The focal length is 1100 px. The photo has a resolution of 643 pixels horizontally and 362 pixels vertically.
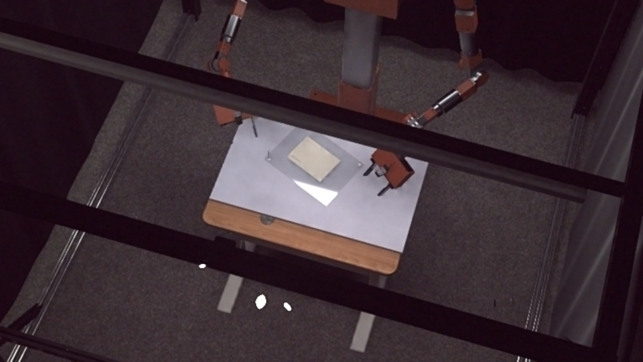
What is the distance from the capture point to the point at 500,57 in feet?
17.516

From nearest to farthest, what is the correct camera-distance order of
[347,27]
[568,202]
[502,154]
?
[502,154] → [347,27] → [568,202]

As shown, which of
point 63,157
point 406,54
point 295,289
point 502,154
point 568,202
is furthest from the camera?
point 406,54

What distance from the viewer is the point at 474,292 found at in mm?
4982

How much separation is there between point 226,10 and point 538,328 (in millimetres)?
2288

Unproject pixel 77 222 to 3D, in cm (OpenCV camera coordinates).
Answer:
(-63.3, 10.7, 284.5)

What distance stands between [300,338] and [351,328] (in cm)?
23.1

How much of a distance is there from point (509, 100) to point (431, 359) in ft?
4.696

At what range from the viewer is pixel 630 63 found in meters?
4.400

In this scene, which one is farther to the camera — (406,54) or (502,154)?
(406,54)

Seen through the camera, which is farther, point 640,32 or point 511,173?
point 640,32

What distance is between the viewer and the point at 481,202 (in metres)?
5.204

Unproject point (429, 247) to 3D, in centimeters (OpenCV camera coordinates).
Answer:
(50.2, 30.8, 508.6)

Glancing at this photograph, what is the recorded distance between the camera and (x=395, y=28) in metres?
5.411

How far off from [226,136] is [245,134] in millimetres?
816

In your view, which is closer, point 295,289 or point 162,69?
point 295,289

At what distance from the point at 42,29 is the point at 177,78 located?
427 millimetres

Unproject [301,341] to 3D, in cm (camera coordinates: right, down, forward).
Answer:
(-8.7, 70.9, 485.4)

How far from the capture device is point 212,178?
524.6 centimetres

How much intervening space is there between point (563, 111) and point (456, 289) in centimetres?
112.7

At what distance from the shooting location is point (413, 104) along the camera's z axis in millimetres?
5465

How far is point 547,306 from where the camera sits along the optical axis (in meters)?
4.953

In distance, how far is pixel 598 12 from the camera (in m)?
4.875
